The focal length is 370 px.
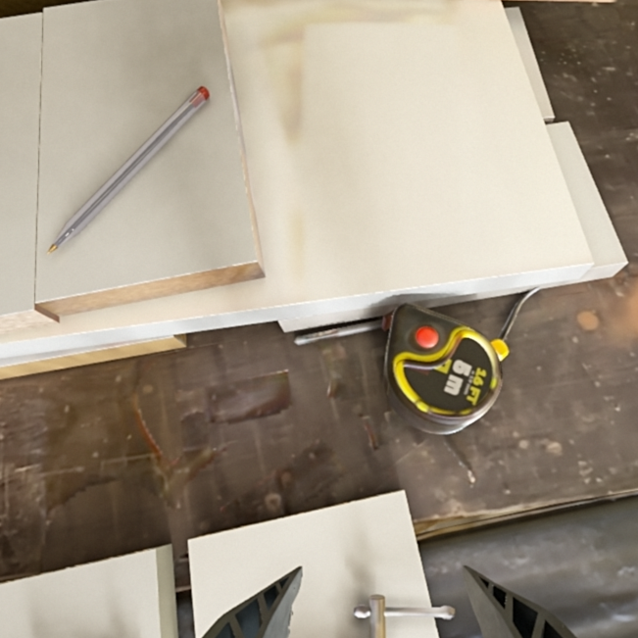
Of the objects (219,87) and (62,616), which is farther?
(219,87)

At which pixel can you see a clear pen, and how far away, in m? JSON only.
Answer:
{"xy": [88, 208], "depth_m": 0.252}

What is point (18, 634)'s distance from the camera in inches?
7.62

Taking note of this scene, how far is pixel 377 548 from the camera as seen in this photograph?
0.598ft

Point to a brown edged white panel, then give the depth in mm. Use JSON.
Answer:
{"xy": [171, 41], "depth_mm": 318}

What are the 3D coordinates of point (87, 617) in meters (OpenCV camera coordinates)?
(-0.119, 0.160, 0.191)

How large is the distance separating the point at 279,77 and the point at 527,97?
18.2cm

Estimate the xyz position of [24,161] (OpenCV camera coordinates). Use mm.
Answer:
(-175, -90, 285)

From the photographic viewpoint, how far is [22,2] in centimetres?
43.5

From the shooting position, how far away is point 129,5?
34.0cm

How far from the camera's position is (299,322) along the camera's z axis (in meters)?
0.258

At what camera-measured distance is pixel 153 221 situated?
25.1 centimetres

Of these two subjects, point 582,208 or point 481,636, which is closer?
point 481,636

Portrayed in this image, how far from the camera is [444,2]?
1.098ft

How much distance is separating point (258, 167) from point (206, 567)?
25.3 cm

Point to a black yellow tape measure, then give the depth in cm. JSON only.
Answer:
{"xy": [418, 378], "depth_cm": 20.3}

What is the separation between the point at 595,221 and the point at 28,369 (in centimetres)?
39.7

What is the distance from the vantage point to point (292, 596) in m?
0.120

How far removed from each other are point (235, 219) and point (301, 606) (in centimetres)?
22.1

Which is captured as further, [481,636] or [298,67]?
[298,67]
